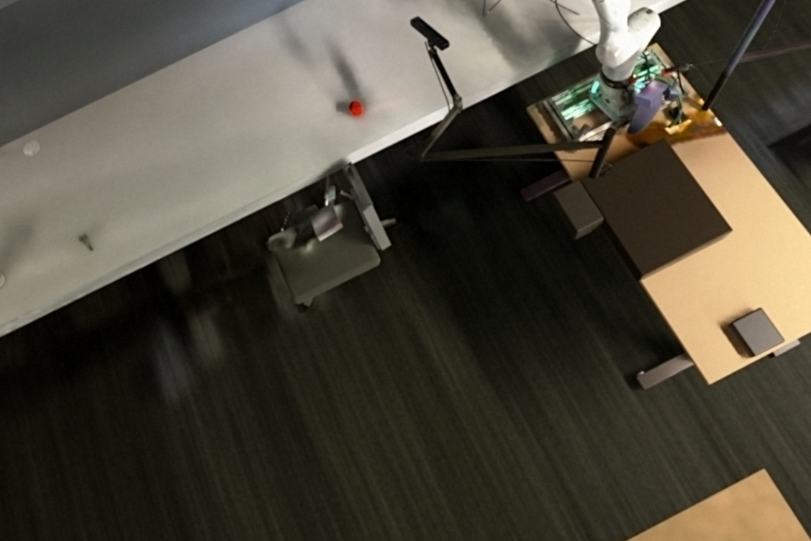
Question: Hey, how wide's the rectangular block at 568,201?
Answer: Around 0.5 feet, I'd say.

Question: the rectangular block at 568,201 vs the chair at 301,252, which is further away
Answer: I think the chair.

